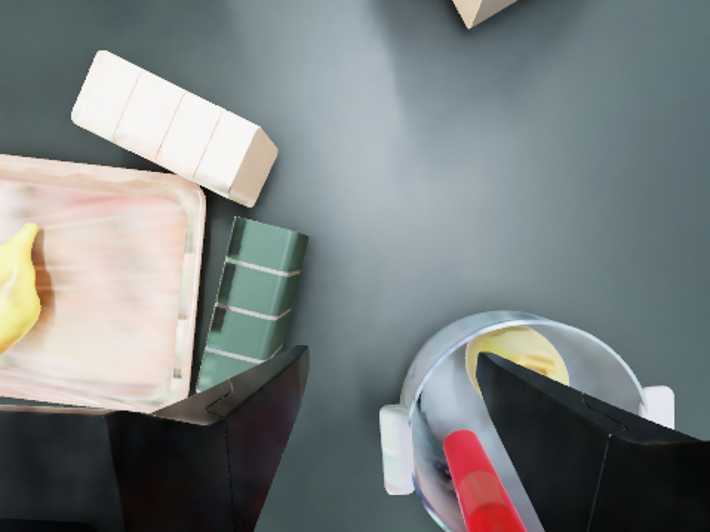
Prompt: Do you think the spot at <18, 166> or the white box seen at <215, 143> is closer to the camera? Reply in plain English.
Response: the white box seen at <215, 143>

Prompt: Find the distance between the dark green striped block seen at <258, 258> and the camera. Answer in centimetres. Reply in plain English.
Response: About 15.3 centimetres from the camera.

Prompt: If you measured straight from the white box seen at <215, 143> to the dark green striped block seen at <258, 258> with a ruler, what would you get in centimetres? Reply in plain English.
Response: 6.3 centimetres

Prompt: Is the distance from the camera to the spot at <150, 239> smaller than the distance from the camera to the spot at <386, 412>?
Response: No

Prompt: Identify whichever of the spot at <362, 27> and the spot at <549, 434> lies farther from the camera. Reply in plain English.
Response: Looks like the spot at <362, 27>.

